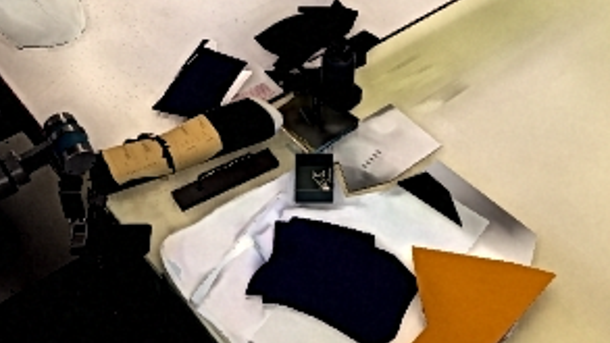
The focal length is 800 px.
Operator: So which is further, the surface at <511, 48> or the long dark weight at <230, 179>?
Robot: surface at <511, 48>
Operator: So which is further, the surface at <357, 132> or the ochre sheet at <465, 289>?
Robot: surface at <357, 132>
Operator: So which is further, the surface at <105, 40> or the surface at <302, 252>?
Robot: surface at <105, 40>
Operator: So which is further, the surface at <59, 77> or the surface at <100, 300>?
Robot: surface at <100, 300>
